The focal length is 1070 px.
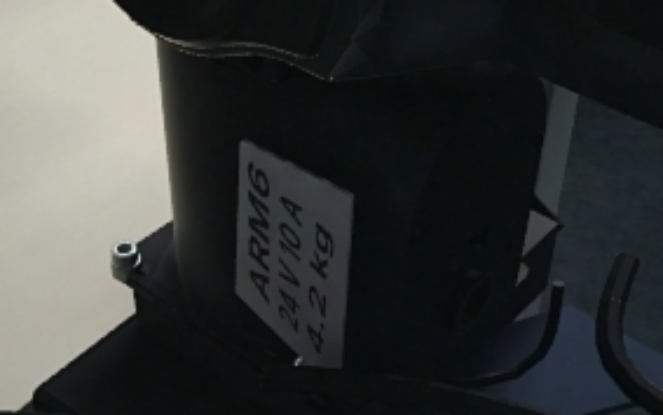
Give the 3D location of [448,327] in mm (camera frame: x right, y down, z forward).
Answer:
(29, 30, 270)

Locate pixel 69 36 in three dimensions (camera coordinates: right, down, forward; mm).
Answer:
(-121, -79, 497)

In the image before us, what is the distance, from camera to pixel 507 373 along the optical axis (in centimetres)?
28.1

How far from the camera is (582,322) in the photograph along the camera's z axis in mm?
324

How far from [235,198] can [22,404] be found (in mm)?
115

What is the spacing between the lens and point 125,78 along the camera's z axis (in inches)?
18.46

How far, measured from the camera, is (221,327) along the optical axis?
0.288 meters

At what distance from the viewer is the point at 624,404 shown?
0.981 ft

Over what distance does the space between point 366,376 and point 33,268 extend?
167 mm

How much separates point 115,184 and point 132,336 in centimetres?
10.5

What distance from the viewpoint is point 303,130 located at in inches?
9.37

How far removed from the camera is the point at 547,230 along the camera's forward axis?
0.319 meters

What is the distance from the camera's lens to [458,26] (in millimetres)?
200

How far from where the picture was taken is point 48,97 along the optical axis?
0.457 meters

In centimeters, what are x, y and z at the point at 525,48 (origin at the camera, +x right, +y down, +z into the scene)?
(3.7, -3.0, 20.6)
